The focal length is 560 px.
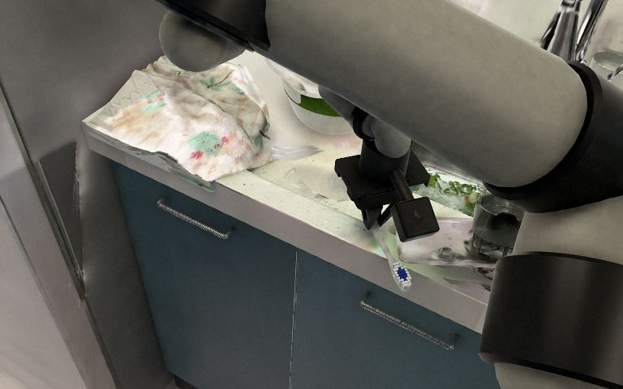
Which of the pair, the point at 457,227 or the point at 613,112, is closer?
the point at 613,112

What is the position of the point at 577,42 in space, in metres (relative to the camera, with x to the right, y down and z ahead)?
(0.441, -0.252, 0.927)

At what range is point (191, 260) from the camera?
3.492ft

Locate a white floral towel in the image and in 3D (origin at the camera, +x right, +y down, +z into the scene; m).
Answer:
(147, 126), at (-0.251, -0.105, 0.852)

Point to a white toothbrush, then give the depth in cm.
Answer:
(401,280), 67.2 cm

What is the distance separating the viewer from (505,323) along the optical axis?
302 mm

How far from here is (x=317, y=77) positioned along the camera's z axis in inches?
11.19

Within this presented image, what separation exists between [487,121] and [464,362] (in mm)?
636

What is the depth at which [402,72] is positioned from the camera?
267 millimetres

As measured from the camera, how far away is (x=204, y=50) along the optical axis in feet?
0.921

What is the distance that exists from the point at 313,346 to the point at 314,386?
0.148 meters

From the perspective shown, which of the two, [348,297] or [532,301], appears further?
[348,297]

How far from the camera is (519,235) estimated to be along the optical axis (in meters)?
0.336

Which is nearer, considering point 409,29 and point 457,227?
point 409,29

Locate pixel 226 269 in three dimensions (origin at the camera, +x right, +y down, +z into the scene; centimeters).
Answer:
(-15.4, 13.7, 101.6)

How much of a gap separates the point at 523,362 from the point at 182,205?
751 mm

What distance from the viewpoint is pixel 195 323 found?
123.4 cm

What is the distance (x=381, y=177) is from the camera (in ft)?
2.124

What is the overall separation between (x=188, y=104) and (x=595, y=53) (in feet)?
2.404
